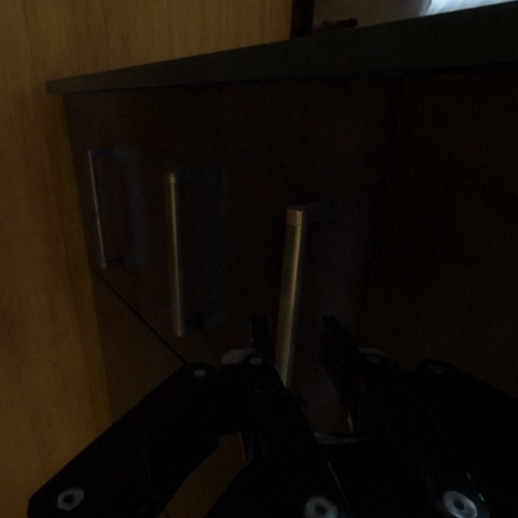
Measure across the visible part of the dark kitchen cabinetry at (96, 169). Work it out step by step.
Actual span ≈ 31.0 cm
Edges: (89, 92), (109, 285)
Span in pixels = √((109 − 89)² + (285 − 92)²) = 194 px
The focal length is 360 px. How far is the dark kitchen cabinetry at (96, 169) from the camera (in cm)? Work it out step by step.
Distance = focal length × actual span / span in pixels = 360 × 31.0 / 194 = 57.5 cm
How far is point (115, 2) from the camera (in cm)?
69.1
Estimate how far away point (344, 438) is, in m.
0.09
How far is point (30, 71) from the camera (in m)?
0.64
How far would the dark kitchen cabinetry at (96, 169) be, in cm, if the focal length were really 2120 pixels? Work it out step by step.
Distance = focal length × actual span / span in pixels = 2120 × 31.0 / 194 = 338.8 cm
